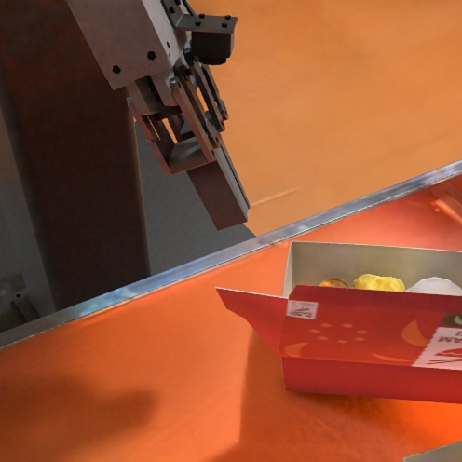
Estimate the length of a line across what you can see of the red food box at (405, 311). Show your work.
Physical size ≈ 12.3 cm
Opposite edges: (399, 399), (411, 246)
Apparent size = sqrt((411 - 399)^2 + (399 - 246)^2) = 153 px
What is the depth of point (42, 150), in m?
0.79
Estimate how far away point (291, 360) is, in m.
0.55
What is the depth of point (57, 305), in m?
0.97
